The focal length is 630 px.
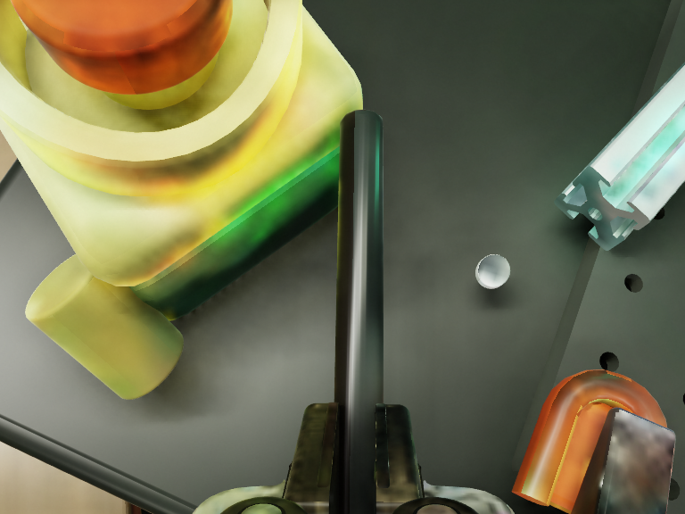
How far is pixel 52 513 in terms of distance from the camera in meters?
0.34

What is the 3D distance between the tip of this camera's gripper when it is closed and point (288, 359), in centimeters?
6.4

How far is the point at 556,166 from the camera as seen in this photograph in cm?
20.6

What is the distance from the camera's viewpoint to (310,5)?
219 mm

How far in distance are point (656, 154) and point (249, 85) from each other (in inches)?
4.60

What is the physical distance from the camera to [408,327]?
0.609ft

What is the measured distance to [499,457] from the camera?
17.6 centimetres

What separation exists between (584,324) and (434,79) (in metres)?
0.10

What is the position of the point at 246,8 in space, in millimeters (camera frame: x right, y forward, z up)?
(-22, 144, 57)

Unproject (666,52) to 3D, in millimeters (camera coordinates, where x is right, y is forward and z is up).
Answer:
(109, 207, 69)

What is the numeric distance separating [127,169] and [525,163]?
0.13 meters

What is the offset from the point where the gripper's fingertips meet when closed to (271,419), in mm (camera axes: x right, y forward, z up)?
(-22, 55, -8)

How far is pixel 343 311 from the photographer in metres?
0.12

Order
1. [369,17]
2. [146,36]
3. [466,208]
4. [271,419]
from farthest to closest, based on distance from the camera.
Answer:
[369,17] > [466,208] > [271,419] > [146,36]

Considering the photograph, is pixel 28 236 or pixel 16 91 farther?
pixel 28 236

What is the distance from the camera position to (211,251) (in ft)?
0.51

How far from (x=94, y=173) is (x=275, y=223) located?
5.2cm

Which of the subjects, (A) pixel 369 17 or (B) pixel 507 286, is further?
(A) pixel 369 17

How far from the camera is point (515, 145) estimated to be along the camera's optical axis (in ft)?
0.68

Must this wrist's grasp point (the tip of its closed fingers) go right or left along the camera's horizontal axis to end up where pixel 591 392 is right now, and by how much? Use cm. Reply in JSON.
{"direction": "right", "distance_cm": 6.1}

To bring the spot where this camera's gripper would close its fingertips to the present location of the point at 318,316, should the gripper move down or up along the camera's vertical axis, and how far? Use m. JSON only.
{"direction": "up", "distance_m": 0.020}

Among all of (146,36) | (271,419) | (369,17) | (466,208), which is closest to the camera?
(146,36)

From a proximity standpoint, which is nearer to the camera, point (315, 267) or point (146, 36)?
point (146, 36)

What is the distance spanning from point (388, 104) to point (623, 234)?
8.5 centimetres

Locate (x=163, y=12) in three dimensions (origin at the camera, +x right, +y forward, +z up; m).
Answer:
(-0.031, 0.109, 0.042)

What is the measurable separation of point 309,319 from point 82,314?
0.213 ft

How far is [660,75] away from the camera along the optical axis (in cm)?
20.4
